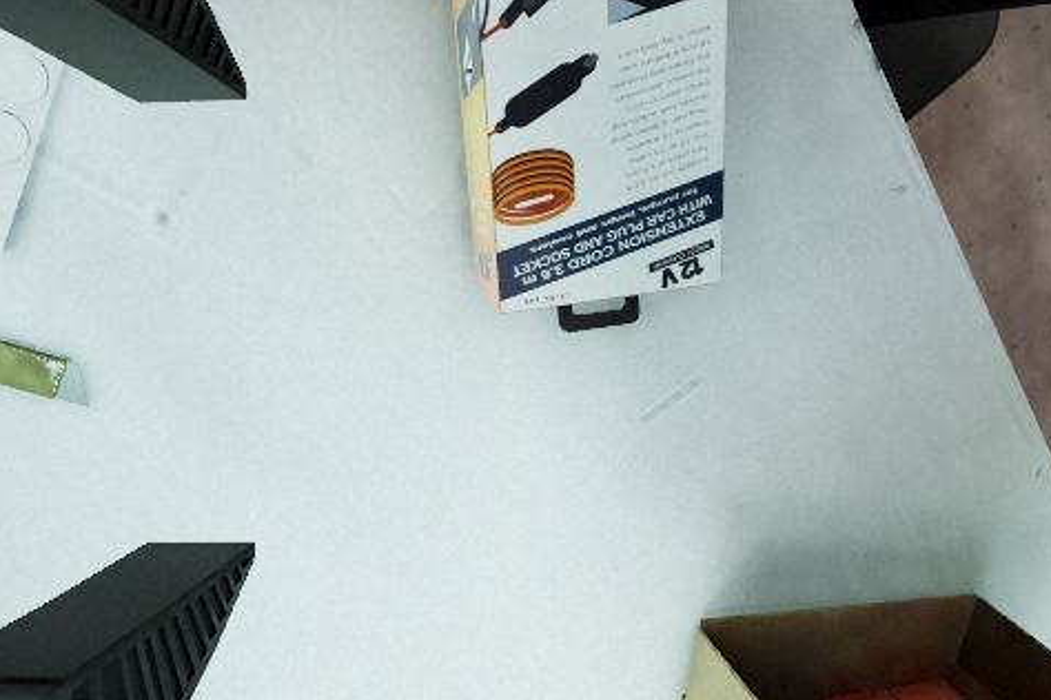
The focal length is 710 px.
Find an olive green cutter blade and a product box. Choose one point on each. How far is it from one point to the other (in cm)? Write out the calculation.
Olive green cutter blade: pixel (49, 382), depth ≈ 29.4 cm
Product box: pixel (595, 32), depth ≈ 26.8 cm
Gap across the image ≈ 26.0 cm
Depth gap = 29.4 − 26.8 = 2.6 cm
Straight-line distance = √(gap across the image² + depth gap²) = √(26.0² + 2.6²) = 26.1 cm
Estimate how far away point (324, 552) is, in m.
0.35
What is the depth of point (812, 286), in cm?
38.8
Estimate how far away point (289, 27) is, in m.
0.28
